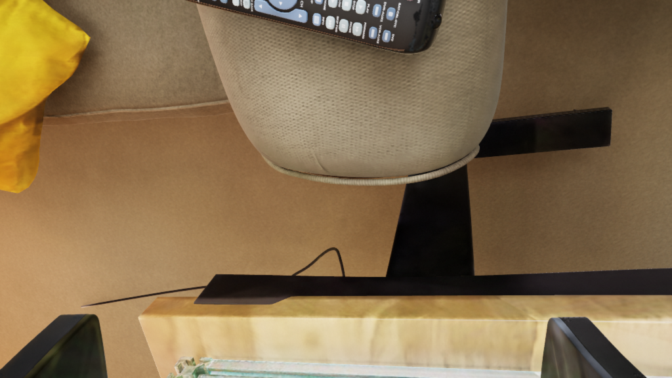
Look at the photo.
Query: Depth estimate for point 227,0, please. Report lengths in centimetres.
Result: 33.0
Query: Depth estimate for point 224,285, please. Report lengths in centimetres.
Result: 52.0
Query: Depth estimate for point 324,160, please. Report lengths in centimetres.
Result: 40.2
